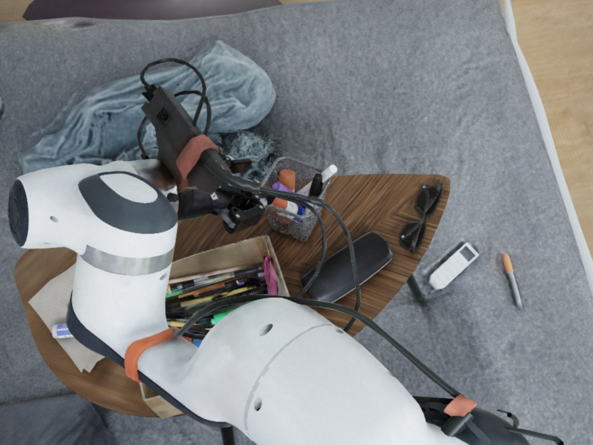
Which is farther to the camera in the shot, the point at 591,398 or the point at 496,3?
the point at 496,3

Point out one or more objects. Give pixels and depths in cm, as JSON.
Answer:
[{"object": "container", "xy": [293, 232], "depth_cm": 110.2}, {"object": "white remote", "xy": [457, 259], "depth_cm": 157.5}, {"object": "pen", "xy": [244, 271], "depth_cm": 104.4}, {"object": "sunglasses", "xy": [415, 228], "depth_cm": 108.1}]

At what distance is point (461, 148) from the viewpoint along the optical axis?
171.9 cm

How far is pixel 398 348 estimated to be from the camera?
50.8 centimetres

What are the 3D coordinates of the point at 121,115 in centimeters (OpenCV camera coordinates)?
(-46.3, -28.3, 174.2)

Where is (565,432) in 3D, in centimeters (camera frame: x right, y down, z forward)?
(56.9, 44.4, 138.3)

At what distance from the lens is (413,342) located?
1502 mm

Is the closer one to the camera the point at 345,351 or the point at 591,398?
the point at 345,351

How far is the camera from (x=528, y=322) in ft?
4.933

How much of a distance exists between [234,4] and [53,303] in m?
1.808

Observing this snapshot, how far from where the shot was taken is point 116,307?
656mm

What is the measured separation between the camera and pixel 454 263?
61.84 inches

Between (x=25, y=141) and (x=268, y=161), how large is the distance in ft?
2.257

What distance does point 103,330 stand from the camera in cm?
66.2

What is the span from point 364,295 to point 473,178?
2.455 ft

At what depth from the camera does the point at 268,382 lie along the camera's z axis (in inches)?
18.57

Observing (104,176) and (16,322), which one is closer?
(104,176)

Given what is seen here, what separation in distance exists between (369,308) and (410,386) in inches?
18.62
